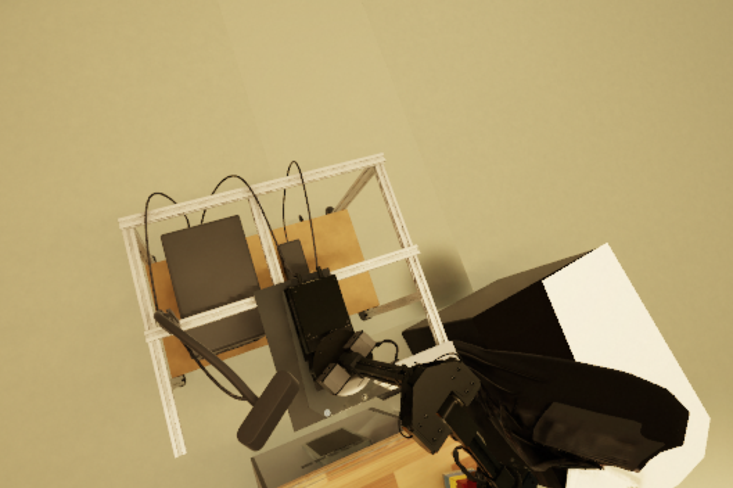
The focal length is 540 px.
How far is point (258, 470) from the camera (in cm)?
122.1
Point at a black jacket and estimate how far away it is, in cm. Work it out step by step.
Position in the image: (585, 402)
Edges: (478, 402), (684, 437)
Apparent size = sqrt((684 - 478)^2 + (437 - 402)^2) = 209 px
Real size ≈ 44.5 cm
Depth = focal length * real size / apparent size = 540 * 44.5 / 209 = 115.0 cm
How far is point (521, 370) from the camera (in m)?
1.117
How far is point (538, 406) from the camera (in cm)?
111.1
